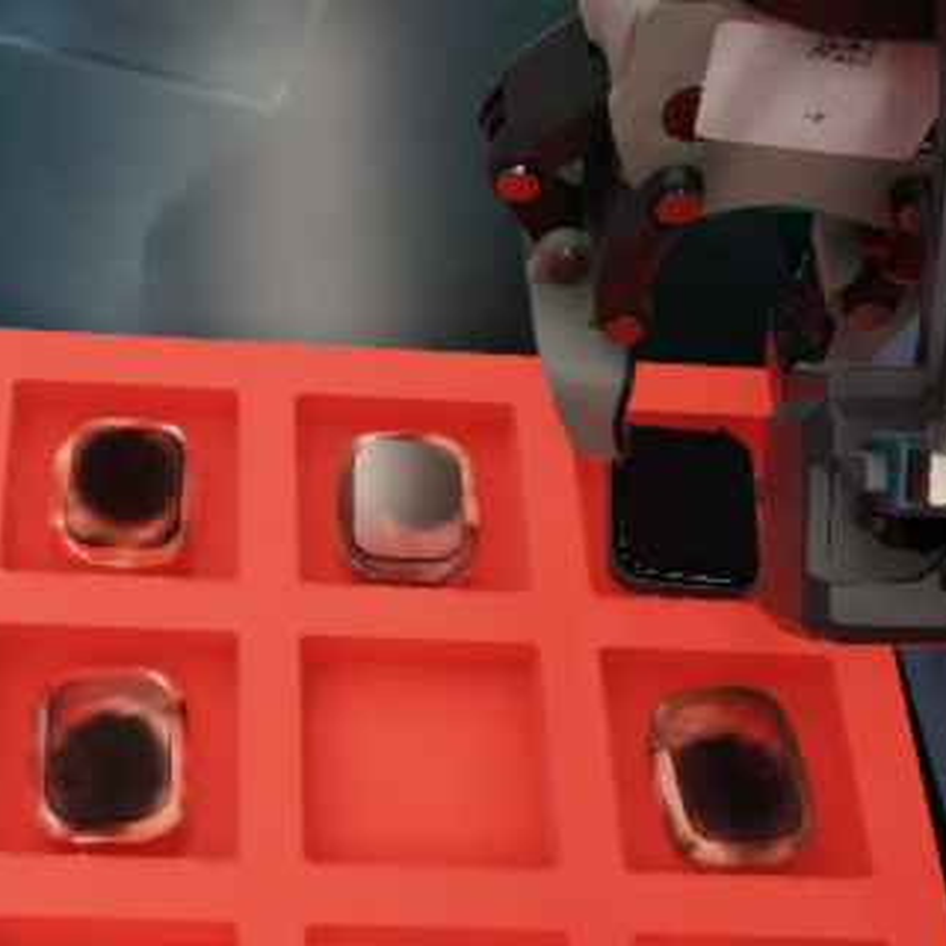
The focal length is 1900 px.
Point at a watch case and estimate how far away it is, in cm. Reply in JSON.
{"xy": [722, 784], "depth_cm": 39.6}
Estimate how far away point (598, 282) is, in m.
0.339
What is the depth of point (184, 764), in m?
0.389
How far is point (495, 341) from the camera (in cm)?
48.5
